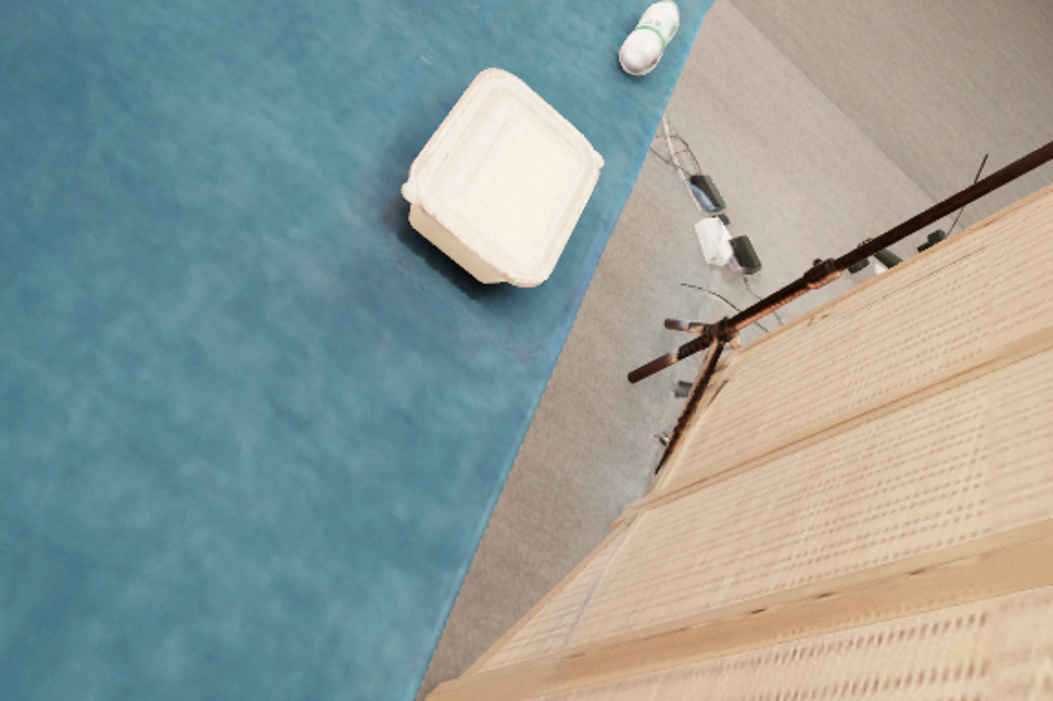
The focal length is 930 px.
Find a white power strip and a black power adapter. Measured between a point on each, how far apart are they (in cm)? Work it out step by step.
White power strip: pixel (720, 235), depth: about 221.5 cm
Black power adapter: pixel (735, 248), depth: about 215.6 cm
Offset across the image: about 4.0 cm
Depth offset = 221.5 - 215.6 = 5.9 cm
Straight-line distance = sqrt(offset across the image^2 + depth offset^2) = sqrt(4.0^2 + 5.9^2) = 7.1 cm
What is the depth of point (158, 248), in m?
0.573
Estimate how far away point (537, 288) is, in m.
0.743
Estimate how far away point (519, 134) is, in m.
0.744
